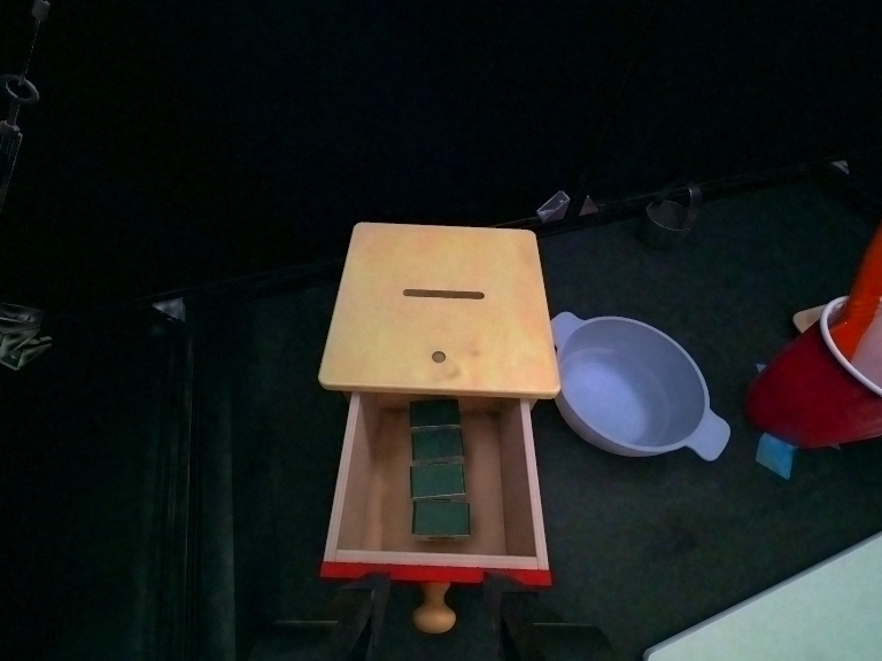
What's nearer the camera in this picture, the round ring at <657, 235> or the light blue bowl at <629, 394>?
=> light blue bowl
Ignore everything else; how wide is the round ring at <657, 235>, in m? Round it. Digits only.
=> 0.06
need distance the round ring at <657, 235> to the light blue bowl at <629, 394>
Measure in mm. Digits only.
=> 217
